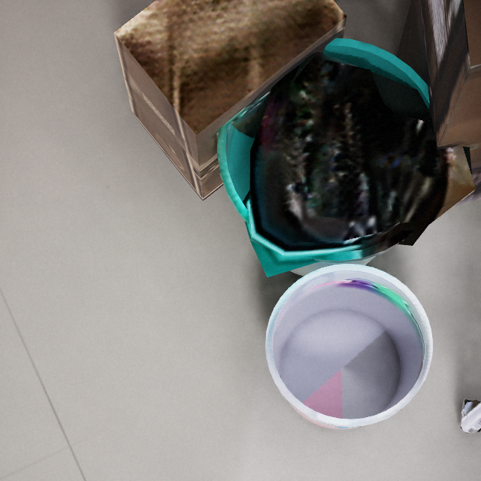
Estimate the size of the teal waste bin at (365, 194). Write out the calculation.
True size ≈ 24.6 cm
Opposite edges: (246, 227), (429, 104)
Apparent size = √((429 − 246)² + (227 − 104)²) = 220 px
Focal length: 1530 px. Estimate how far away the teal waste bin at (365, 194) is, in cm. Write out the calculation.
Distance from the camera = focal length × true size / apparent size = 1530 × 24.6 / 220 = 171.1 cm
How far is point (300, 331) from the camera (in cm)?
185.8
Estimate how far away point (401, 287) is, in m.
1.69
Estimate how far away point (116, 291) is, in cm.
187.6
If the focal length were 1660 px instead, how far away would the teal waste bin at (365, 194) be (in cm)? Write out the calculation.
Distance from the camera = focal length × true size / apparent size = 1660 × 24.6 / 220 = 185.6 cm
